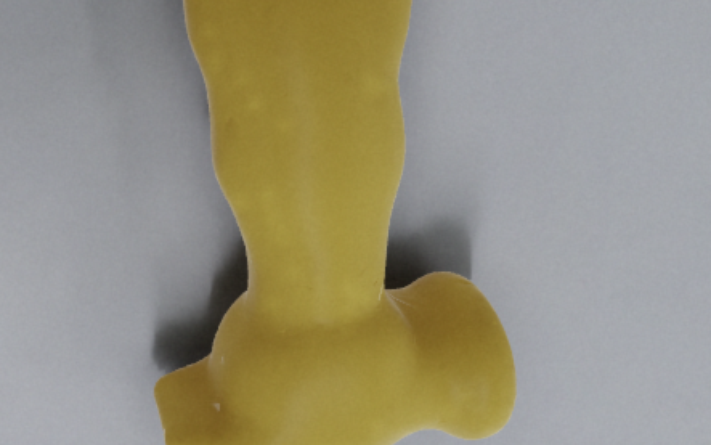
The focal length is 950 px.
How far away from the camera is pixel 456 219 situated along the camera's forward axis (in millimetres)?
223

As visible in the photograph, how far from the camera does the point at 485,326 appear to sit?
0.20m

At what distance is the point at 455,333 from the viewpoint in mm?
200

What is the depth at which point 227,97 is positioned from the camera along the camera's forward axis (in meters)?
0.17

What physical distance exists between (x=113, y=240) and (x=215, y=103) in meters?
0.04

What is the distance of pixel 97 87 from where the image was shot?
0.18 metres

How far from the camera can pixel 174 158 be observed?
191mm

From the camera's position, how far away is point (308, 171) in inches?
6.63

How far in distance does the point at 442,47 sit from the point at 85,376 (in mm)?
107

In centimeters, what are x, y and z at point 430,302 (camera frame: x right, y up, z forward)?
(1.6, -1.7, 20.7)

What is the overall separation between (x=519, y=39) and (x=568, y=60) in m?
0.01

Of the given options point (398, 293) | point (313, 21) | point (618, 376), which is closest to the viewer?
point (313, 21)

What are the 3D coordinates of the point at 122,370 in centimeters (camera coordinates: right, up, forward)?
(-5.3, -3.4, 21.3)

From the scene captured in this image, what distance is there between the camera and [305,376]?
185mm

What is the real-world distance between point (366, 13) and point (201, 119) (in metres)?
0.04

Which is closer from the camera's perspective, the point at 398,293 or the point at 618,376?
the point at 398,293
